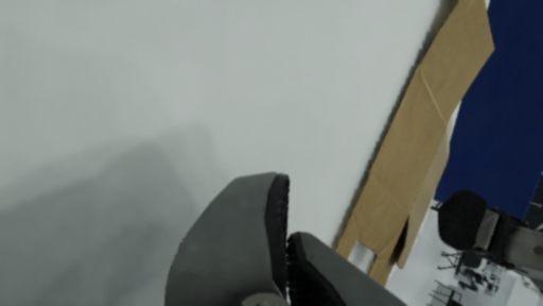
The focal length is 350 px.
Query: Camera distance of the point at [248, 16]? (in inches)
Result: approximately 4.1in
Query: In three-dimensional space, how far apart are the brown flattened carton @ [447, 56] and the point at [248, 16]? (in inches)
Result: approximately 7.9in
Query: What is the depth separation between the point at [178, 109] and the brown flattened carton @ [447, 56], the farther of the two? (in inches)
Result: approximately 6.3in
